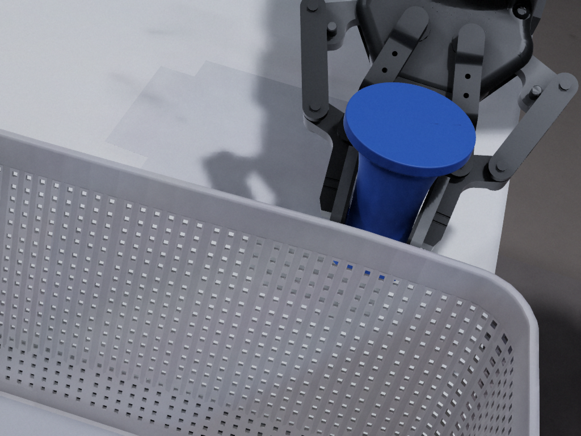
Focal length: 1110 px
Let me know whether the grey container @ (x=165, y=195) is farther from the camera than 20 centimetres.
yes
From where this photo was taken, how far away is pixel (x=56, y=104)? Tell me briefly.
Measured from the camera, pixel (x=56, y=104) is 63.8 centimetres away.
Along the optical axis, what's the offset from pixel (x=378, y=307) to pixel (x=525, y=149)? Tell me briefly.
Pixel (x=525, y=149) is more remote from the camera than pixel (x=378, y=307) by 10.5 centimetres.
